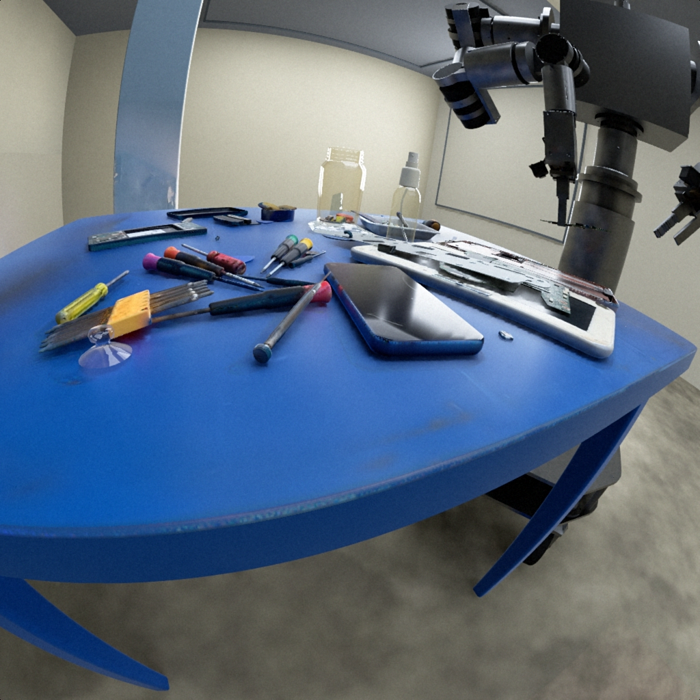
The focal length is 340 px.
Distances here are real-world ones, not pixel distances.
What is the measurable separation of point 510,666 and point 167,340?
0.967 meters

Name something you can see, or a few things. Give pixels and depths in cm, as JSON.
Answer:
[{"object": "yellow bit holder", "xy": [129, 310], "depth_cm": 15.4}, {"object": "black phone", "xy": [387, 317], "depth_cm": 19.1}, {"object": "opened phone", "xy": [192, 229], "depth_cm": 39.5}, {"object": "silver precision screwdriver", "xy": [260, 349], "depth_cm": 14.8}, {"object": "clear jar", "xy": [338, 182], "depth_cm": 51.5}]

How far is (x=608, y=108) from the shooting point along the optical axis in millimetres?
438

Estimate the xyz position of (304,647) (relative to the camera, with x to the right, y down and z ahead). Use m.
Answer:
(-0.102, 0.665, 0.552)

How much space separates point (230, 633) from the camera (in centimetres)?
55.1

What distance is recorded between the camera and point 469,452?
0.382 feet

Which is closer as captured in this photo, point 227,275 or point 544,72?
point 227,275

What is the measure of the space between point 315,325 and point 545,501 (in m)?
0.592

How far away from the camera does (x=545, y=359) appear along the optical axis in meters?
0.196

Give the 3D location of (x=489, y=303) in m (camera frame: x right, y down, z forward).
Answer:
(0.111, -0.037, 0.256)

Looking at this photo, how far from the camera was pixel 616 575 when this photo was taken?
684mm

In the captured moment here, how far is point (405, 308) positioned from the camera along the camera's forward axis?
0.683ft

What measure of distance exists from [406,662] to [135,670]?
0.564 metres

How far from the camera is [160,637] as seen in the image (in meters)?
0.491

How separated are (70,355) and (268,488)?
13.0 cm

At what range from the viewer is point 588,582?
2.254 ft

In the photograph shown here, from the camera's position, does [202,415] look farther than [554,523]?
No

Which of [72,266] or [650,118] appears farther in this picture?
[650,118]
